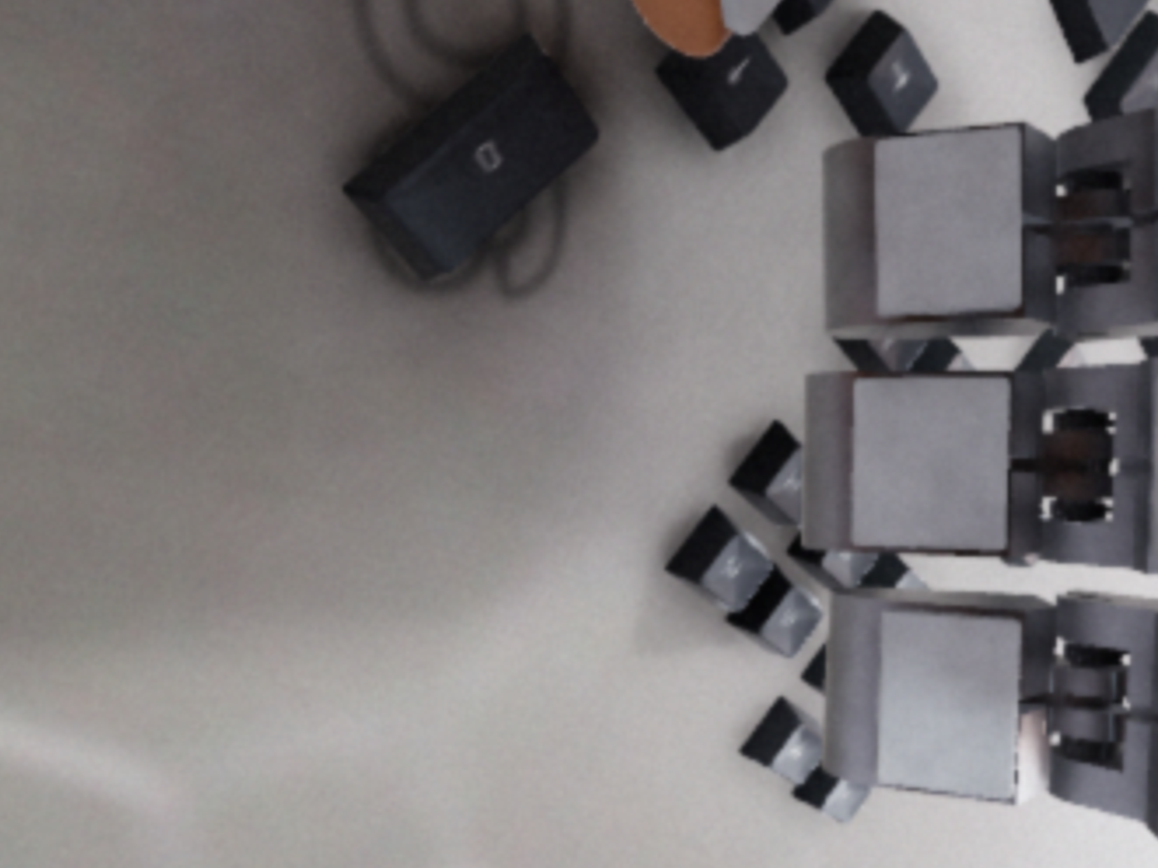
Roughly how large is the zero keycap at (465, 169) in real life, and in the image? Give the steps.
True size ≈ 3.5 cm
Edges: (385, 238), (566, 83)
Apparent size = √((566 − 385)² + (238 − 83)²) = 238 px
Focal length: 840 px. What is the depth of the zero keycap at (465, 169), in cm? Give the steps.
Distance from the camera = focal length × true size / apparent size = 840 × 3.5 / 238 = 12.4 cm
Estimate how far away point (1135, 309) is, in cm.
12.5
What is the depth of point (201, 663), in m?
0.131
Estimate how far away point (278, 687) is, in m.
0.138
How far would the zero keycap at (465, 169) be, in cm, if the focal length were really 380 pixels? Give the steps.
Distance from the camera = focal length × true size / apparent size = 380 × 3.5 / 238 = 5.6 cm
